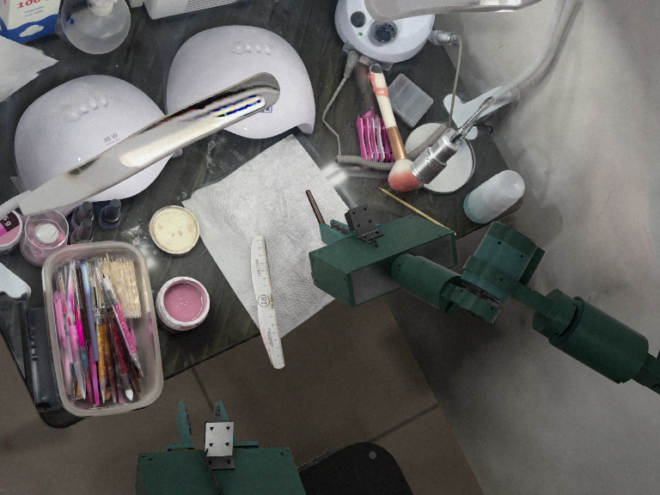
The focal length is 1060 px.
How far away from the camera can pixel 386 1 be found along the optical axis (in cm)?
106.9

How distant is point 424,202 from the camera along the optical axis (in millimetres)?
1467

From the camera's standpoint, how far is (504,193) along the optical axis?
139.4 centimetres

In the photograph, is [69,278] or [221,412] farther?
[69,278]

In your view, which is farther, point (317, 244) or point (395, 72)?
point (395, 72)

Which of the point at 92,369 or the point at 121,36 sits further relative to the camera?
the point at 121,36

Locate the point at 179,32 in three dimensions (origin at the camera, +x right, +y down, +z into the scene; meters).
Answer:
(-0.202, -0.288, 1.421)

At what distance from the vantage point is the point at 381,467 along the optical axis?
1724mm

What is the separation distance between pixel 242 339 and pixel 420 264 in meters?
0.287

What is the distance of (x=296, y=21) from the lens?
4.857ft

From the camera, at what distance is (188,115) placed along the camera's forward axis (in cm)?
102.9

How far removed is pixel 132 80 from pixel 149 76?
24 mm

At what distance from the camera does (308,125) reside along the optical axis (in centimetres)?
140.1

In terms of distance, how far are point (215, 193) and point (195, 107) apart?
350 millimetres

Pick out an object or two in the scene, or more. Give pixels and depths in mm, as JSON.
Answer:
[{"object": "long pink nail brush", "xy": [73, 344], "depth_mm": 1240}]

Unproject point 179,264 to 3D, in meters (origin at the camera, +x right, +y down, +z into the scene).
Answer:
(-0.190, 0.021, 1.336)

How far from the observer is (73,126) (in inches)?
49.41

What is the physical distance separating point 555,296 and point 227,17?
24.46 inches
